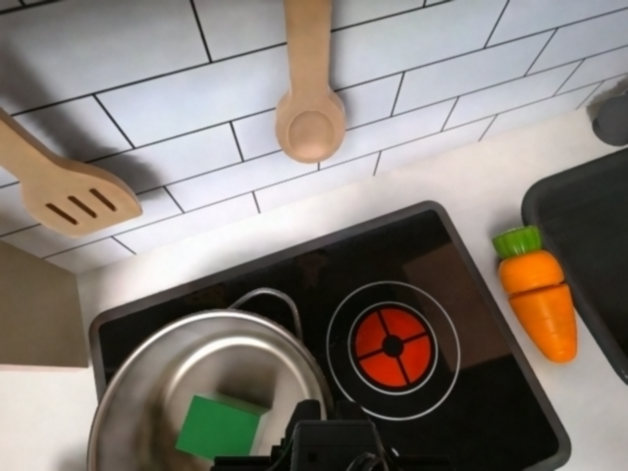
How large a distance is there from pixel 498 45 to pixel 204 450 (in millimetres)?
270

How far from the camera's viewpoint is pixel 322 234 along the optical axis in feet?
0.93

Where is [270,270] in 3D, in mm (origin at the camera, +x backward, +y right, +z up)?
(-269, -32, -26)

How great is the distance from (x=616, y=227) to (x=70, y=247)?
0.47 m

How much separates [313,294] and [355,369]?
0.06 meters

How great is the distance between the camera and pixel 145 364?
0.20 metres

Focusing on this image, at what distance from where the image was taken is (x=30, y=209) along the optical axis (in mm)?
159

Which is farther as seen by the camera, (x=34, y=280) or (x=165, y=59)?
(x=34, y=280)

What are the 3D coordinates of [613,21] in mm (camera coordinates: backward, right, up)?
(-226, 185, 132)

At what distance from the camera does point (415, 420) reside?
23.4 centimetres

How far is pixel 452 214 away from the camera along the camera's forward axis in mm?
290

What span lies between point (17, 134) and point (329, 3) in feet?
0.37

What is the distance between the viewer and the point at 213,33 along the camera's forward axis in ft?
0.47

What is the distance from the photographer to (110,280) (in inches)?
10.67

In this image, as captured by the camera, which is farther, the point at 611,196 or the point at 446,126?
the point at 611,196

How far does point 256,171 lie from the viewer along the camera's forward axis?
23.6cm

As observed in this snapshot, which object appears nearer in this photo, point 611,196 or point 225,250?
point 225,250
